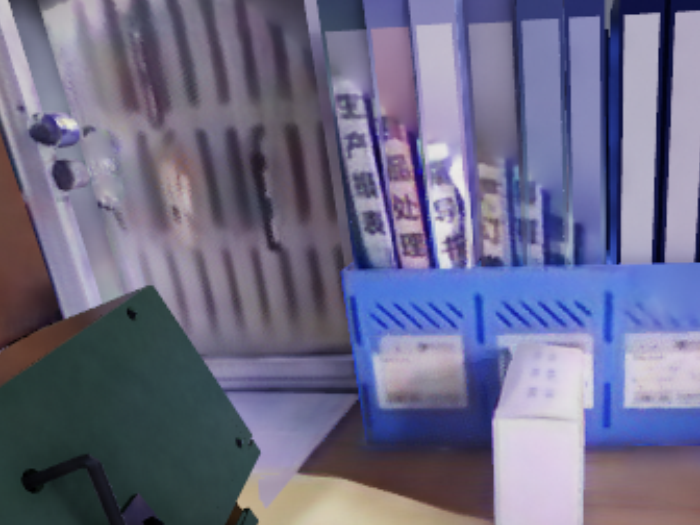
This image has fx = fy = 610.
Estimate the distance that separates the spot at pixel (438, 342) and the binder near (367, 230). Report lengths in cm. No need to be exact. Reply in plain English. Approximately 9 centimetres.
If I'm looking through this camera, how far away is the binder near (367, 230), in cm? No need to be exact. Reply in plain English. About 45 centimetres from the camera.
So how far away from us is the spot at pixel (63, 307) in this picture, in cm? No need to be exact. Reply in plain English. Roughly 65 centimetres from the viewpoint.
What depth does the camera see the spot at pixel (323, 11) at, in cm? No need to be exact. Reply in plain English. Roughly 42 centimetres.
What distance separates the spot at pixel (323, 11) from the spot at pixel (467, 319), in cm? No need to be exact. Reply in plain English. Around 22 centimetres.
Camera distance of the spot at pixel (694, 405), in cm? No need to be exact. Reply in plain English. The depth is 38 centimetres.
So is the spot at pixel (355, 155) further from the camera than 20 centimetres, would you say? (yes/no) Yes.
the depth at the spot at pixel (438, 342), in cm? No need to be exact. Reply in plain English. It's roughly 43 centimetres from the lens.
